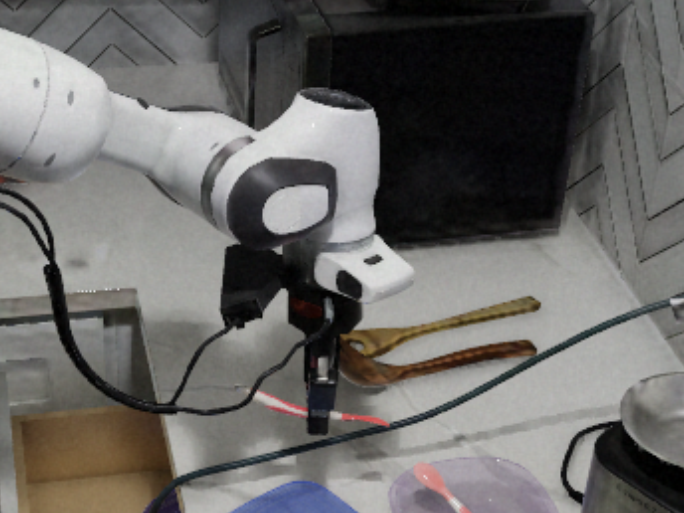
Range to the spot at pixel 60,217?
It's about 2.00 metres away.

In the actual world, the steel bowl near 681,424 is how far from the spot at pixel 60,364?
Roughly 0.92 metres.

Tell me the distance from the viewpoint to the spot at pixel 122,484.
Around 1.85 metres.

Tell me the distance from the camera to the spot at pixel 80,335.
The depth is 1.91 metres.

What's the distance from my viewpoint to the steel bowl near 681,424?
Roughly 1.29 metres.

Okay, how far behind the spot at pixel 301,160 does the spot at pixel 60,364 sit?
Approximately 0.62 metres.

